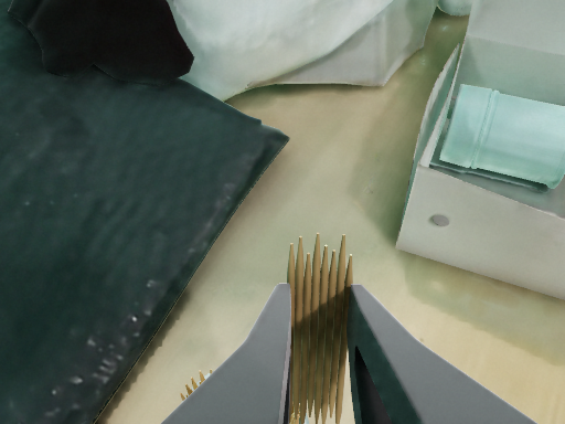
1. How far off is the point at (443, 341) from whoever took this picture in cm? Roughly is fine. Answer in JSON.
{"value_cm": 27}
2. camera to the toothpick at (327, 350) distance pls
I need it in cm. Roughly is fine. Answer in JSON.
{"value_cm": 14}
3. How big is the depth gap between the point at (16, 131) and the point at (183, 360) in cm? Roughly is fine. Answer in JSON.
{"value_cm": 5}
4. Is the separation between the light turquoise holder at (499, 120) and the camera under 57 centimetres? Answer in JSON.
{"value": true}
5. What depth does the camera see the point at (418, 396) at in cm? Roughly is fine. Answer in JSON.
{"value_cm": 8}
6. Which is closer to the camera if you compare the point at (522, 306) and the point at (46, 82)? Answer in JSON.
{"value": "point at (522, 306)"}
